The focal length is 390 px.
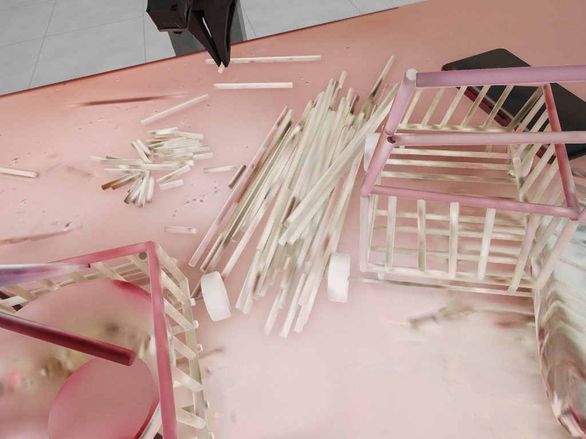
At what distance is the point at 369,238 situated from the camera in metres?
0.229

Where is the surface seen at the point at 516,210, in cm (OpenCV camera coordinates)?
(10.0, -0.4, 17.6)

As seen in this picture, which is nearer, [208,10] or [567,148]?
[567,148]

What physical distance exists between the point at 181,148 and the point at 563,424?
1.081 ft

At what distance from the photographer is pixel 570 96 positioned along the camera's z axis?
0.353 meters

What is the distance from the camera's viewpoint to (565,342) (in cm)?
17.9

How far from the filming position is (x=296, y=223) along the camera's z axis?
0.282m

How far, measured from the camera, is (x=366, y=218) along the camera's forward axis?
19.7 centimetres

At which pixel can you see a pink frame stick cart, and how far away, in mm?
(221, 311), 240 mm

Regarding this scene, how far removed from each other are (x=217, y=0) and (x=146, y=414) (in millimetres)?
338

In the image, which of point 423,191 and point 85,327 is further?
point 85,327

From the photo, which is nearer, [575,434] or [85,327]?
[575,434]

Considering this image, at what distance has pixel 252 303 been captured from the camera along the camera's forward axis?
0.262 metres

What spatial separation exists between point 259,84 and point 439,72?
1.099 ft

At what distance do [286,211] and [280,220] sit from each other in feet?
0.036

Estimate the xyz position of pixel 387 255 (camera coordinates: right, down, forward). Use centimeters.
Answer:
(5.0, 1.9, 21.2)

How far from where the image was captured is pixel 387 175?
27.8 centimetres

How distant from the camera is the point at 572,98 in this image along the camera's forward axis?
35.1 centimetres
